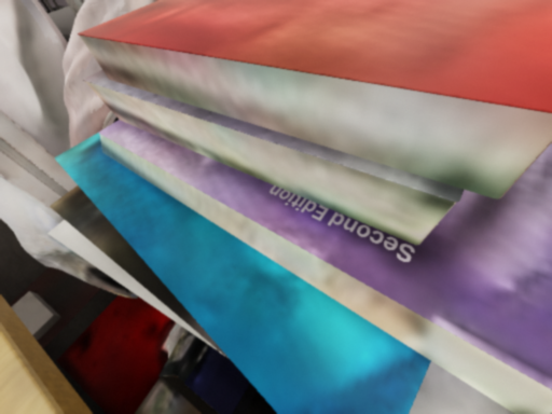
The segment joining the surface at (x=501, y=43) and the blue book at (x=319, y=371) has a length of 11.4 centimeters.
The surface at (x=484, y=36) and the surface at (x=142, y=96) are 15.0 centimeters apart.
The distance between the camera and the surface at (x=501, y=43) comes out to 6.4 centimeters.
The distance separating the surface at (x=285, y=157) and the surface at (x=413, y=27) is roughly 6.0 centimeters.
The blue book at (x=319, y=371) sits 8.6 centimeters from the camera.
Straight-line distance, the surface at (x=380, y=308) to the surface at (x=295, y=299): 3.3 centimeters.
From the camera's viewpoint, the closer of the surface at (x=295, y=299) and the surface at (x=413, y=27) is the surface at (x=413, y=27).
